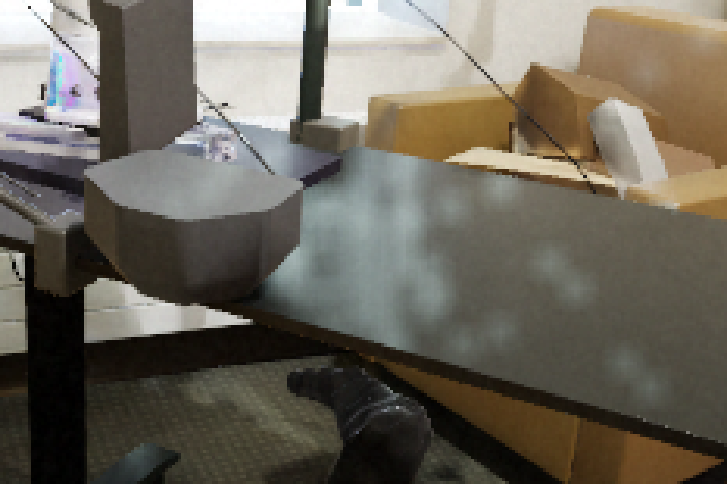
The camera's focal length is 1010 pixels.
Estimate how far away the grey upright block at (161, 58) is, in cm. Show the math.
Real span ≈ 11.6 cm
Edge pixels: (97, 64), (196, 55)
Span in pixels = √((196 − 97)² + (64 − 55)²) = 99 px
Depth = focal length × real span / span in pixels = 1010 × 11.6 / 99 = 118.3 cm
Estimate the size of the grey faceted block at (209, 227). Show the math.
Real span ≈ 21.6 cm
Edge pixels: (85, 227), (298, 227)
Span in pixels = 298 − 85 = 213 px
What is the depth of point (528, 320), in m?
1.00
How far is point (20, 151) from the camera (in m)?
1.34
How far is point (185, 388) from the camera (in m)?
2.32
